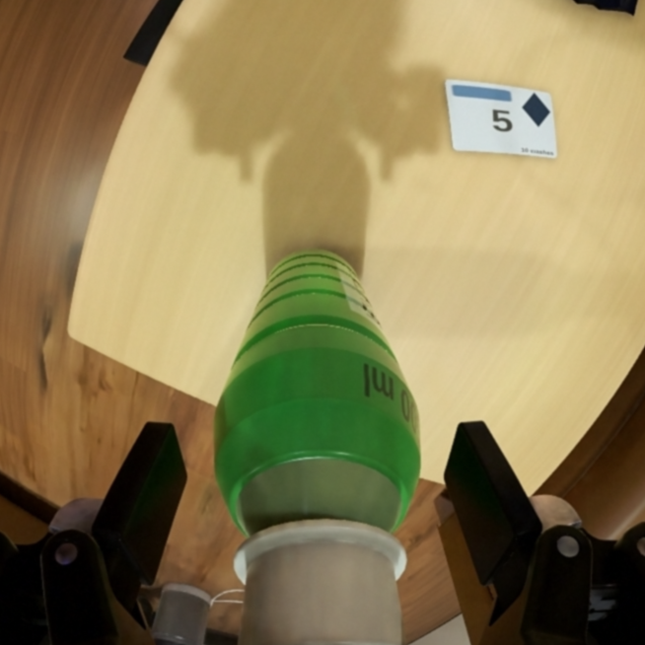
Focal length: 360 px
distance from the green plastic bottle at (317,388) to the white card at (484,126) is roughly 21.5cm
The Euclidean distance from the spot at pixel (538,474) to the spot at pixel (465,205) measures 29.7cm.
As far as I can tell, the green plastic bottle at (317,388) is 8.1cm from the camera.
The image puts the white card at (484,126) at a depth of 20.0cm.
The range from the camera to the spot at pixel (549,472) is 32.5cm.
Relative to the camera, the spot at pixel (597,460) sits at a depth of 51.0cm.
The segment joining the spot at pixel (112,347) and the spot at pixel (597,460) has a length of 75.9cm.
